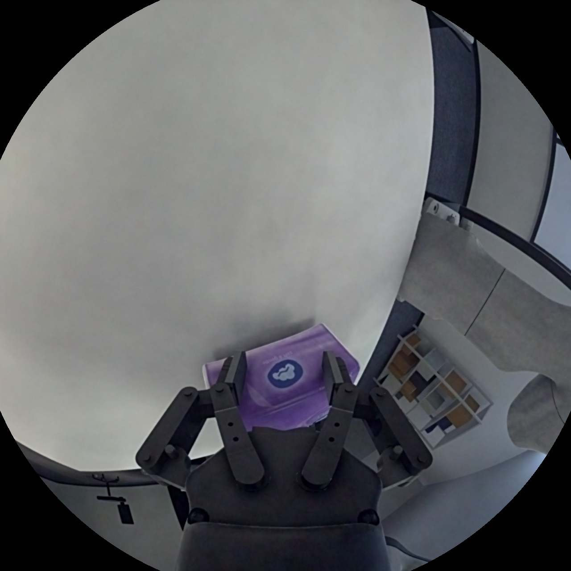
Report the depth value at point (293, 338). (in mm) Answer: 186 millimeters
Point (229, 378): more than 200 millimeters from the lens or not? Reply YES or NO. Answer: NO
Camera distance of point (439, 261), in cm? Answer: 21.6 centimeters
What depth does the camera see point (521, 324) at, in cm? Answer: 12.4 centimeters
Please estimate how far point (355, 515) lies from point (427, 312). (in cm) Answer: 30.5 centimeters
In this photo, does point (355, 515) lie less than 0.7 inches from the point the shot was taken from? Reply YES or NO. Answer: NO
